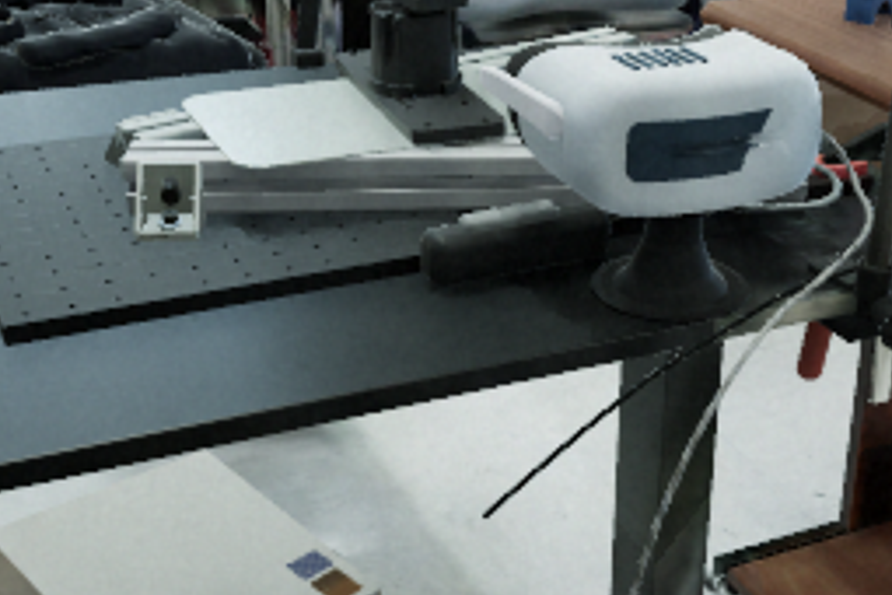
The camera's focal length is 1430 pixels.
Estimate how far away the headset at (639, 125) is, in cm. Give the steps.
Actual span ≈ 18.2 cm
Edges: (518, 138), (821, 107)
Span in pixels = sqrt((821 - 518)^2 + (138 - 107)^2) = 305 px
Depth = focal length * actual span / span in pixels = 1430 * 18.2 / 305 = 85.3 cm
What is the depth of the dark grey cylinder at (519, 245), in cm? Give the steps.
Actual span ≈ 4.2 cm
Edges: (512, 206), (525, 272)
Span in pixels = sqrt((525 - 512)^2 + (272 - 206)^2) = 67 px
Depth = focal length * actual span / span in pixels = 1430 * 4.2 / 67 = 89.6 cm
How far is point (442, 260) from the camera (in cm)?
87.0
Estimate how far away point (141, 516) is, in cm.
167.3
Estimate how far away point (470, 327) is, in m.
0.839
